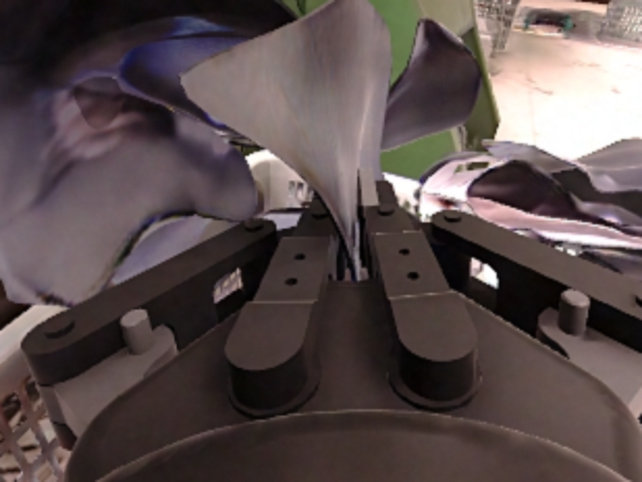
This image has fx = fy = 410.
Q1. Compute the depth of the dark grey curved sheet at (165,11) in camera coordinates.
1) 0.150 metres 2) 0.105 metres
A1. 2

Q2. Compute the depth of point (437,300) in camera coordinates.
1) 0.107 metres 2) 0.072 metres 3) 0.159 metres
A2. 2

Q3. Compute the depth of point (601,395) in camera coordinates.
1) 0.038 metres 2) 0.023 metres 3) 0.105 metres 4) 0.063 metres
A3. 4

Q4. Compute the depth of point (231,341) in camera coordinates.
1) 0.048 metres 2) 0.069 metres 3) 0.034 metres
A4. 2

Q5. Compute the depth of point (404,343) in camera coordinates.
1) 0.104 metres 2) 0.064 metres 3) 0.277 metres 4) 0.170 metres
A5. 2

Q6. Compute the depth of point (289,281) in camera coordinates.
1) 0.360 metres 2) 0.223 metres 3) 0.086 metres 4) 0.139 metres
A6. 3

